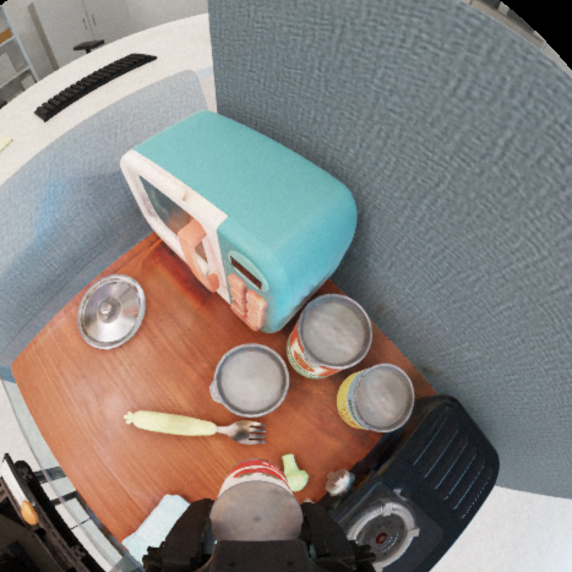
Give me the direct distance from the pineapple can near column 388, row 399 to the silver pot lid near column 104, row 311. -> 0.329m
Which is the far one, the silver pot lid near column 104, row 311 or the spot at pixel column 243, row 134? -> The silver pot lid near column 104, row 311
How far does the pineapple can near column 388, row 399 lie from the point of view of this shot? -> 0.245m
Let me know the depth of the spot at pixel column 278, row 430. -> 0.265m
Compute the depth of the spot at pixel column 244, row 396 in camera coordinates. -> 0.231m
